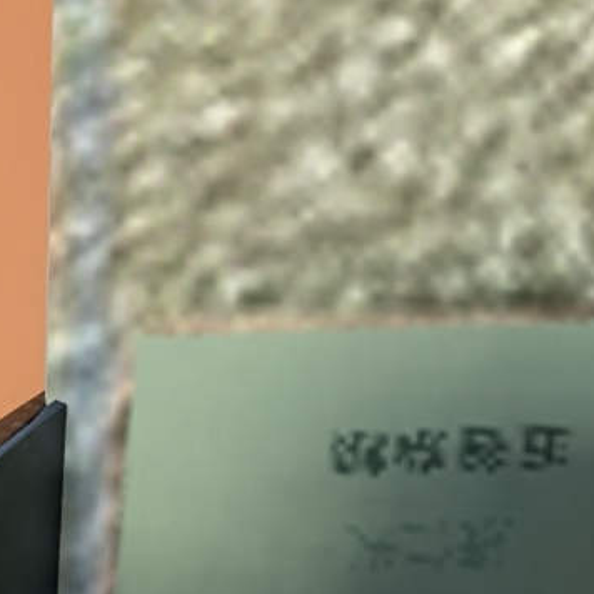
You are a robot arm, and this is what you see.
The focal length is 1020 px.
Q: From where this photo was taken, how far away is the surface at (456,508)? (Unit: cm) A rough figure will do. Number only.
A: 12
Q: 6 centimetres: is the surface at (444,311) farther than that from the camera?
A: Yes.
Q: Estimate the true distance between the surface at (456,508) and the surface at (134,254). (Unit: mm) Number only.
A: 51
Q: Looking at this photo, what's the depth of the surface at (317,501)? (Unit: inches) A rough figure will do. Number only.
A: 5
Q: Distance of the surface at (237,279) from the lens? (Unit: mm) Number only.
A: 129
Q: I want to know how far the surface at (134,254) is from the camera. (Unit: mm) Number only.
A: 131
